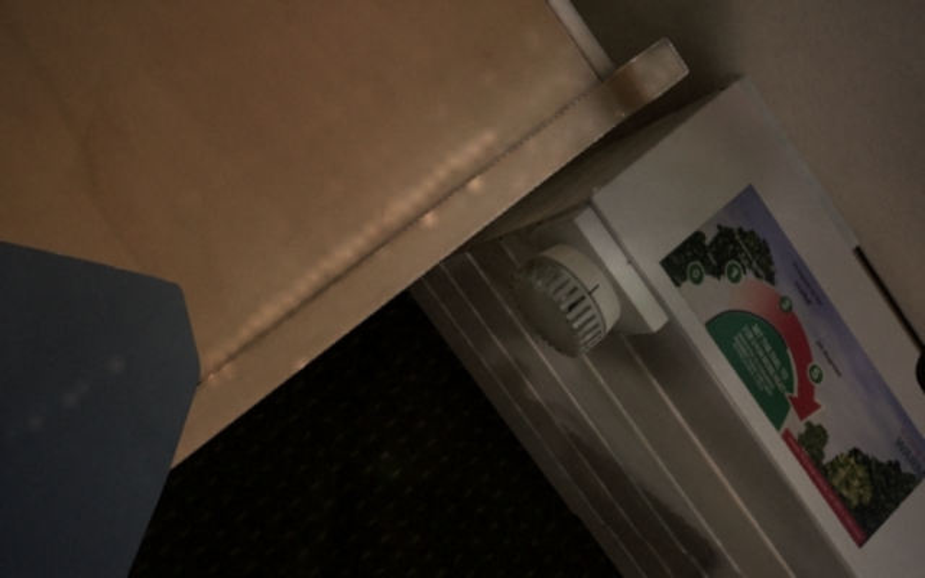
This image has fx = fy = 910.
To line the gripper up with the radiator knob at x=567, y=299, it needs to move 2 inches right.
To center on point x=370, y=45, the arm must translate left.
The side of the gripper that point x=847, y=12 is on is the right.
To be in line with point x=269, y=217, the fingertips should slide 3 inches left.
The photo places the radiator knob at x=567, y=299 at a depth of 19 inches.
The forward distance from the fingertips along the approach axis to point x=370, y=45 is 11 inches.
